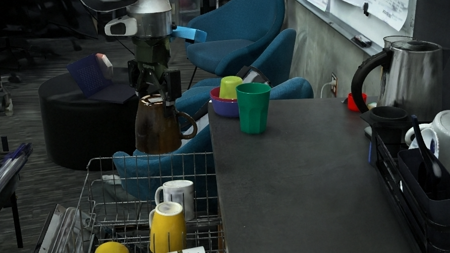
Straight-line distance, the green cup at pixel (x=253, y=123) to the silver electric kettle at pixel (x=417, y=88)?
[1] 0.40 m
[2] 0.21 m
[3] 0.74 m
[1]
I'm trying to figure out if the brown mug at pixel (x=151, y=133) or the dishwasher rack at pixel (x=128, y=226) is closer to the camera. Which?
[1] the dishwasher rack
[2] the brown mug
[2]
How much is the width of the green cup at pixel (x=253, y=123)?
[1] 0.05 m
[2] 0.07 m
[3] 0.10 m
[2]
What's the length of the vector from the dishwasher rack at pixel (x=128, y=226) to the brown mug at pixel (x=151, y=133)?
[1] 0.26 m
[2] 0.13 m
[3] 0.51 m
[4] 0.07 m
[3]
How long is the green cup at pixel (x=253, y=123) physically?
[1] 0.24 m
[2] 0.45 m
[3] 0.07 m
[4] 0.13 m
[4]
